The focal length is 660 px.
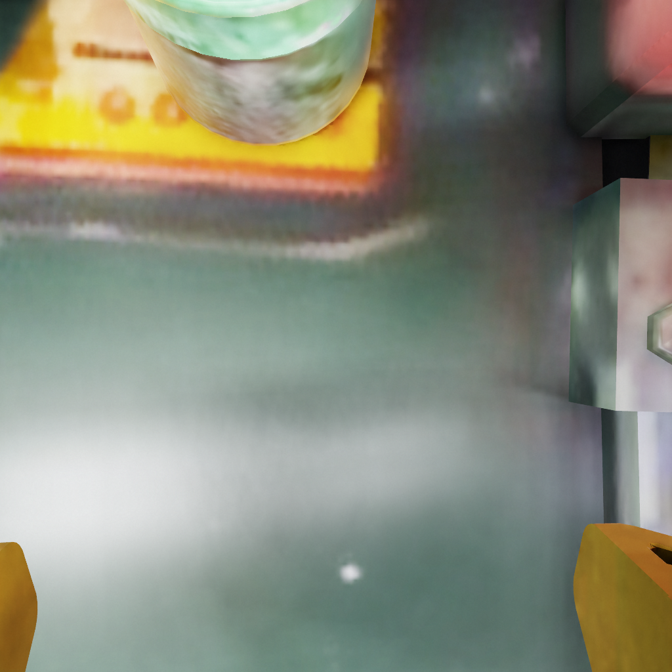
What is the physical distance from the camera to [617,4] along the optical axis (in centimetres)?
14.8

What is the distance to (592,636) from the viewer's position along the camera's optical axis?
0.088m

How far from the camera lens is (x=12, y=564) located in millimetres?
84

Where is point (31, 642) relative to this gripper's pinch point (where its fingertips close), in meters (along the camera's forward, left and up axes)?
(-0.001, 0.037, -0.012)

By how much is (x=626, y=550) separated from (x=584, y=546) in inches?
0.47

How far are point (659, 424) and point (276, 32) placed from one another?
12.1cm

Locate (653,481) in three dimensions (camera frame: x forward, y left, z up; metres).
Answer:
(0.156, -0.075, -0.034)

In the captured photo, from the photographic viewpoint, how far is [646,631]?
73 mm

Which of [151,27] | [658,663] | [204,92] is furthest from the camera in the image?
[204,92]

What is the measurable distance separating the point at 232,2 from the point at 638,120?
111 millimetres

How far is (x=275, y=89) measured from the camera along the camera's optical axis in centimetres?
14.0

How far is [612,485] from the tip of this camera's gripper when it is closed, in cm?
10.9

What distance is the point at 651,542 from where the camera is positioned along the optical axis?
0.080 m

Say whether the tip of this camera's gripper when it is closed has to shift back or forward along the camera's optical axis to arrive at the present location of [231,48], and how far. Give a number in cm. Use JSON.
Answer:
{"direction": "forward", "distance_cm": 2.9}

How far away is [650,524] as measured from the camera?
155mm

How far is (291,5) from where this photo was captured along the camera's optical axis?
0.106m

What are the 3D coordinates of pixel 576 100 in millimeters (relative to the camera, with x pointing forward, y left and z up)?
(171, -62, 61)

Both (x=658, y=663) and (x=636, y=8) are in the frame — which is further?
(x=636, y=8)

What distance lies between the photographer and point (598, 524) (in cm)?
8.6

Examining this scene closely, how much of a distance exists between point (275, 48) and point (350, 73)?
0.124 feet

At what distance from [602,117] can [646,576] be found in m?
0.125

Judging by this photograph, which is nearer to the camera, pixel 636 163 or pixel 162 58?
pixel 162 58

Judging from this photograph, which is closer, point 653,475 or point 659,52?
point 659,52

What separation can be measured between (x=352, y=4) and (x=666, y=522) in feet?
0.438

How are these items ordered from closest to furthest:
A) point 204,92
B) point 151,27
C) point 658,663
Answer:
point 658,663, point 151,27, point 204,92

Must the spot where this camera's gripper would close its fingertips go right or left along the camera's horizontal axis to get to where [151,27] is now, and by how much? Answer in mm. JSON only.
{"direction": "left", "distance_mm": 31}

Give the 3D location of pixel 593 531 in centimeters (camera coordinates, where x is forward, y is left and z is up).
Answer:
(8.7, -3.4, -2.6)
